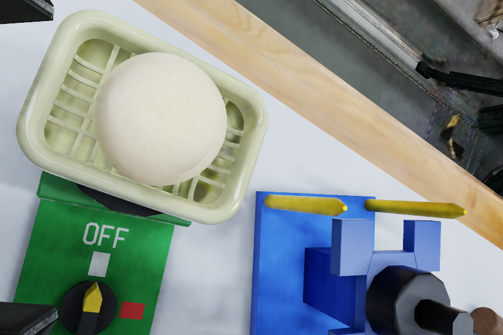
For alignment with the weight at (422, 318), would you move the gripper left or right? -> right
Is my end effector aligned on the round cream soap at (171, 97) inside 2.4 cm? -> no
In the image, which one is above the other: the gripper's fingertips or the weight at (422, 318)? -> the gripper's fingertips
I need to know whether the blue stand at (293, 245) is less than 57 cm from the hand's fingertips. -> yes
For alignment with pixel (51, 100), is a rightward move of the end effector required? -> no
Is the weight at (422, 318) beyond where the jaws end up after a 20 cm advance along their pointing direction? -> no
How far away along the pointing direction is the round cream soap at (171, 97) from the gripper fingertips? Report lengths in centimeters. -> 1.6
